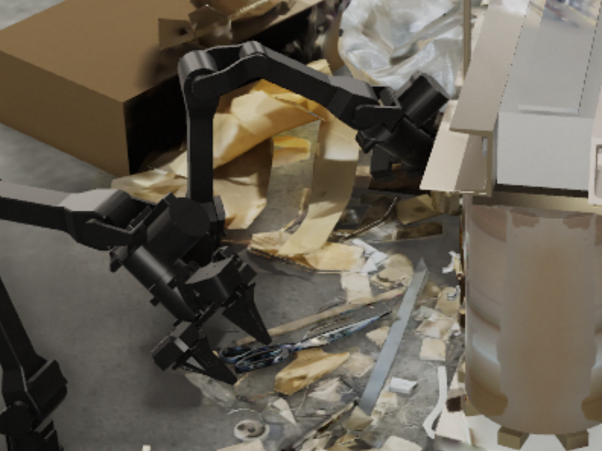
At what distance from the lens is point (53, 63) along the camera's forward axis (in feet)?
11.218

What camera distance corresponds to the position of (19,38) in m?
3.507

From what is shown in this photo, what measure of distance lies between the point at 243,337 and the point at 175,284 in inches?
22.14

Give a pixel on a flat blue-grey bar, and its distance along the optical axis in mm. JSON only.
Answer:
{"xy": [403, 313], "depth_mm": 2988}

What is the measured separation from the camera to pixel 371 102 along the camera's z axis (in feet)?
9.575

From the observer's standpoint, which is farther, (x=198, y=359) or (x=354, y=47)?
(x=354, y=47)

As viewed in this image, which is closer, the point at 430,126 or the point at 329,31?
the point at 430,126

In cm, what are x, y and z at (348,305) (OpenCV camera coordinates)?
(7.4, 12.4, 301.2)

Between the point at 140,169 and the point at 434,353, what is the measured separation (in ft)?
2.402

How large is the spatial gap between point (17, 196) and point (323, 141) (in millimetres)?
959

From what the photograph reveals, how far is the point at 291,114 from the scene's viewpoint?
334.9cm

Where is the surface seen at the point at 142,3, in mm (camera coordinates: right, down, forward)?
(-293, -410, 3612)

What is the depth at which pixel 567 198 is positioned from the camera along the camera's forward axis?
7.507 feet

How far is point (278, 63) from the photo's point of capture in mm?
2869

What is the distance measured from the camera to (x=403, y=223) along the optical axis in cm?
321.1

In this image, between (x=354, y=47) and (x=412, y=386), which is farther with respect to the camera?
(x=354, y=47)

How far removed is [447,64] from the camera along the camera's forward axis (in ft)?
10.677

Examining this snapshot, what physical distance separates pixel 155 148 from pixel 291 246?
1.230ft

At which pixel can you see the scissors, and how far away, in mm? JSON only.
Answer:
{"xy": [268, 354], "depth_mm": 2901}
